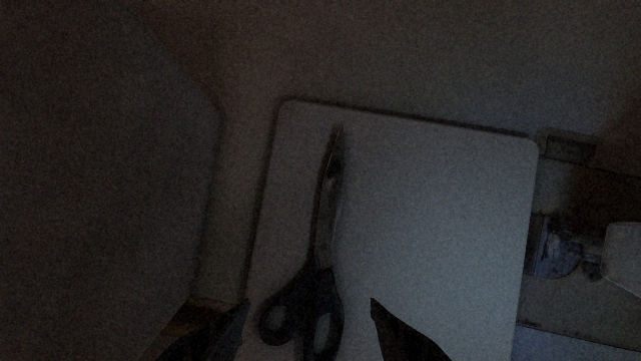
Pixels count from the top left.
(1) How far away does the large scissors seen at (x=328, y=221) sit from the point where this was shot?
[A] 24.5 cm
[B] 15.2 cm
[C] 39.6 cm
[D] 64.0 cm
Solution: [A]
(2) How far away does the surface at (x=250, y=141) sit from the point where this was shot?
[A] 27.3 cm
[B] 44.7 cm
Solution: [A]
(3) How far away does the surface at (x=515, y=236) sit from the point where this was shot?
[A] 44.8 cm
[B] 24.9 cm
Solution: [B]
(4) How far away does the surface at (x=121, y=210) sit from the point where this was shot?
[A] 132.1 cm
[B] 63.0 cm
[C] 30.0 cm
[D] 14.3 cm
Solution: [D]
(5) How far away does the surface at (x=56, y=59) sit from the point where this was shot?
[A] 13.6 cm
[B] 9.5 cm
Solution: [B]
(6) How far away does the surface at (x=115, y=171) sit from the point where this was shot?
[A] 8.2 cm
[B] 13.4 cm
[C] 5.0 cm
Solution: [B]
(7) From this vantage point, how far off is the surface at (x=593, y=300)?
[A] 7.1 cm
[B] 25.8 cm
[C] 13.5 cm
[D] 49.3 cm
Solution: [B]
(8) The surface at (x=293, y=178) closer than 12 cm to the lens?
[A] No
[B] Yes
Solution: [A]
